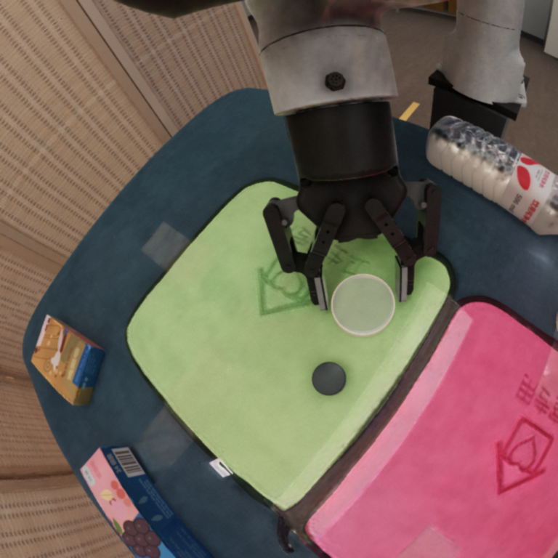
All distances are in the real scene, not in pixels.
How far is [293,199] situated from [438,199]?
0.110 m

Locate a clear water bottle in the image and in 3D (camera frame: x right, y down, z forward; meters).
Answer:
(479, 158), at (0.217, -0.130, 0.238)

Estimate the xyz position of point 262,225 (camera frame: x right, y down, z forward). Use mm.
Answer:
(-19, -63, 335)

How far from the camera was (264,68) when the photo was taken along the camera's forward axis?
15.2 centimetres

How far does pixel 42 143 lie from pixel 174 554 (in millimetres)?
824

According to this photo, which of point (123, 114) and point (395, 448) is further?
point (123, 114)

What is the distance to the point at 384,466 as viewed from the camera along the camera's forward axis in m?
0.198

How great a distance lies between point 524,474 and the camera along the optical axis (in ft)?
0.494

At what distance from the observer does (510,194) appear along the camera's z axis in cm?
23.1

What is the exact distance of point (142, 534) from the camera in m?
0.177

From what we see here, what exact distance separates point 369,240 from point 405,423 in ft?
0.600

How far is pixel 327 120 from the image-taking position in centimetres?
14.9

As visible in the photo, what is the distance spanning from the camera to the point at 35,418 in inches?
23.81

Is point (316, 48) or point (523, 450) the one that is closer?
point (316, 48)

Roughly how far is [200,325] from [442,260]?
0.865 ft

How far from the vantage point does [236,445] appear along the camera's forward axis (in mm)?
240

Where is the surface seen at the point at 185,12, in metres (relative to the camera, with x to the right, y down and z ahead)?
(-0.034, -0.098, 0.069)

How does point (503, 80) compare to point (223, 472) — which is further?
point (503, 80)
